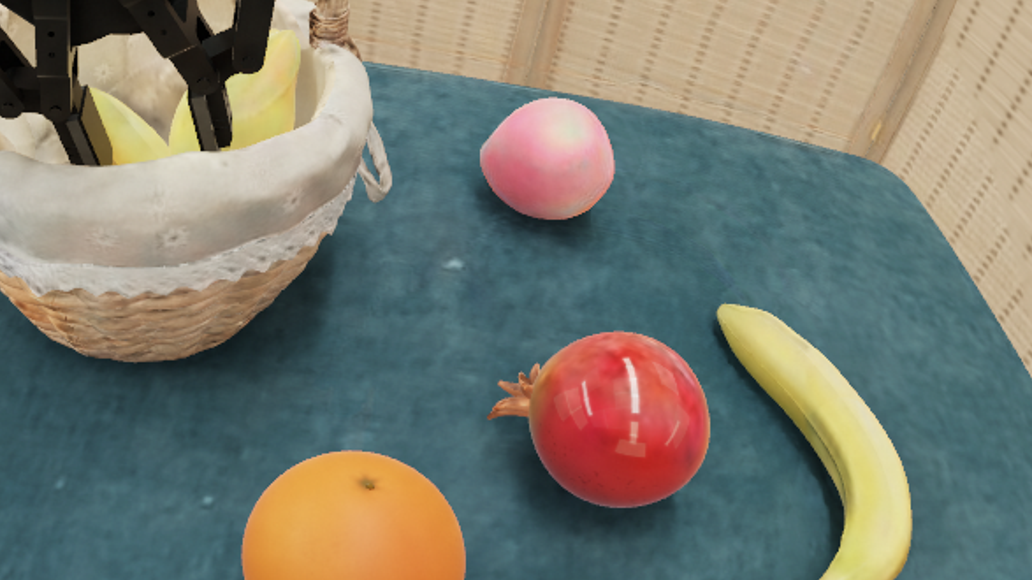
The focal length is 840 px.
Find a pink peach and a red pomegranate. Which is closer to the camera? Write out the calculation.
Pink peach: pixel (552, 157), depth ≈ 46.5 cm
Red pomegranate: pixel (633, 440), depth ≈ 31.5 cm
Depths: 31.5 < 46.5
Closer: red pomegranate
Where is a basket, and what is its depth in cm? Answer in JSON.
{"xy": [136, 285], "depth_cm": 30.0}
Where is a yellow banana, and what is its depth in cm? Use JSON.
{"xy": [867, 473], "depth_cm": 36.5}
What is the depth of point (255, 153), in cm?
29.6
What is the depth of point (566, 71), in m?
1.131
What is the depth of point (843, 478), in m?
0.374
